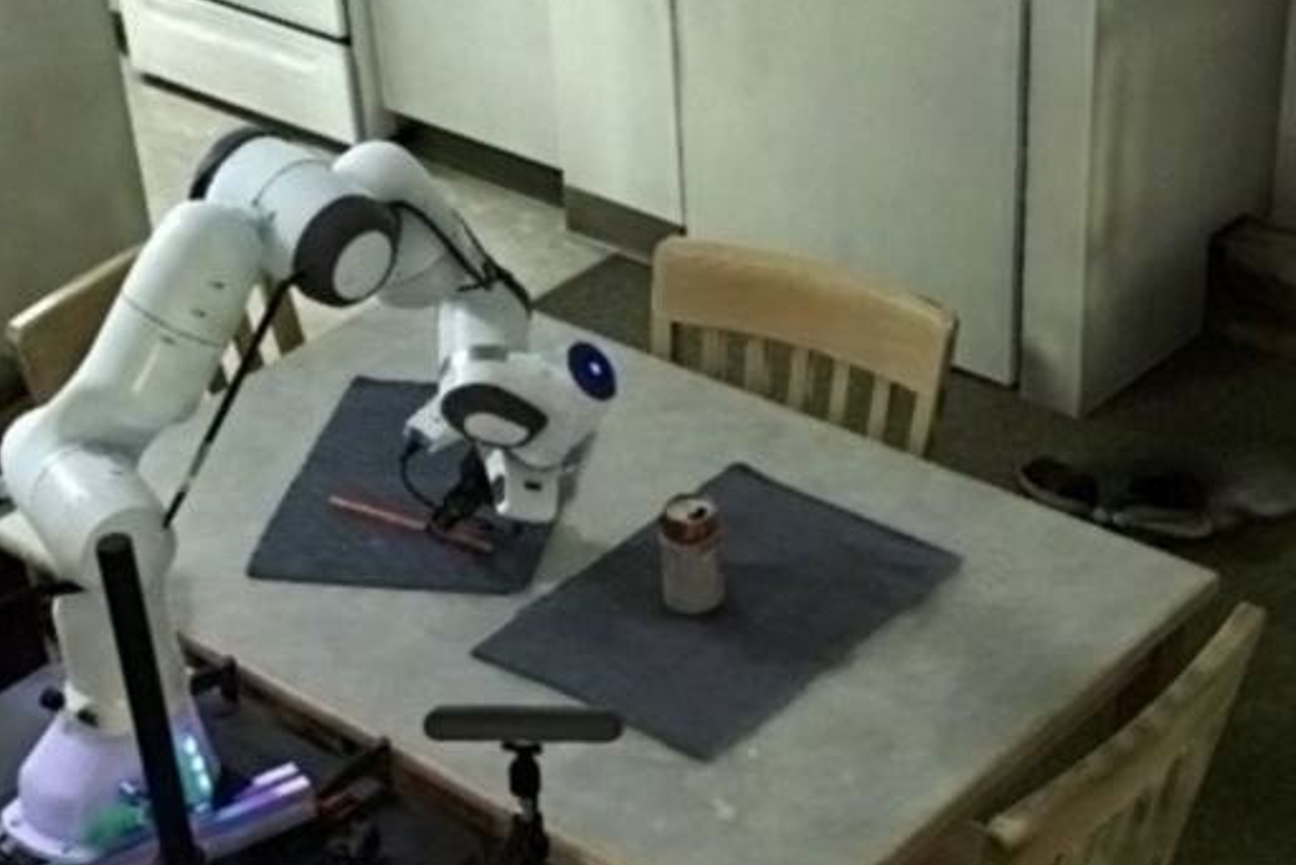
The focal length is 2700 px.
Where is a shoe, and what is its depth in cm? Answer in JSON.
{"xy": [1185, 508], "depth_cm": 419.8}
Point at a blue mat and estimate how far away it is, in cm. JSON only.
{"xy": [790, 612], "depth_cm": 289.7}
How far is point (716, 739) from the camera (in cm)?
273.6
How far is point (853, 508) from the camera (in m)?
3.048
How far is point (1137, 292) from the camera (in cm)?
451.8
